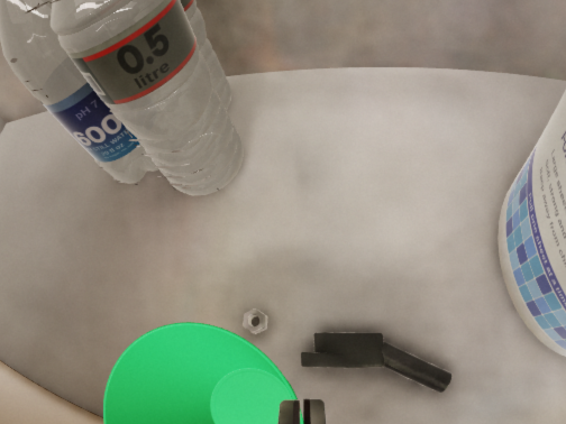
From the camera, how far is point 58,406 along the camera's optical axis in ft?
0.55

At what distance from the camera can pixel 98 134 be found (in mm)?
196

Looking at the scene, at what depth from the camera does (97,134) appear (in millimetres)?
196

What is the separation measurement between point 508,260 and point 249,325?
16.1cm

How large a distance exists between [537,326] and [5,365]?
427 mm

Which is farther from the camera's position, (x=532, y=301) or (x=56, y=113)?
(x=56, y=113)

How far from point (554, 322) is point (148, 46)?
0.25 meters

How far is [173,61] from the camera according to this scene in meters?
0.14

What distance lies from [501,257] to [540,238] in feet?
0.18

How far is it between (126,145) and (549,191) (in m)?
0.26

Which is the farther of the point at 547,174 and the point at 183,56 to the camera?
the point at 183,56

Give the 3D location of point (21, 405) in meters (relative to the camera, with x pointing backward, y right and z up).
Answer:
(-0.136, -0.171, -0.128)

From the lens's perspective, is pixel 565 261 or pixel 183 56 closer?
pixel 565 261

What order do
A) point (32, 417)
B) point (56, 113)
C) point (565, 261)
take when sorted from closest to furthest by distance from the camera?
point (565, 261) < point (32, 417) < point (56, 113)

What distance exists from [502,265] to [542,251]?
0.05m

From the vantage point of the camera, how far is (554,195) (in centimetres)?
10.8

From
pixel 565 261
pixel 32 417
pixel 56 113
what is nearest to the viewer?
pixel 565 261

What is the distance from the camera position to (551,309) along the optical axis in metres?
0.12

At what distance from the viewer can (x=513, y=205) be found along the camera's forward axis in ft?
0.52

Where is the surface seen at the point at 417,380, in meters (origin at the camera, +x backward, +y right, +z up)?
(-0.149, 0.071, -0.093)

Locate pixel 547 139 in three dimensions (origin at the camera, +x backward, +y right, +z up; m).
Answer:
(-0.120, 0.132, 0.034)

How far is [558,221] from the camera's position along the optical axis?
10.5cm

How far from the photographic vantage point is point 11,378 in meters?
0.18
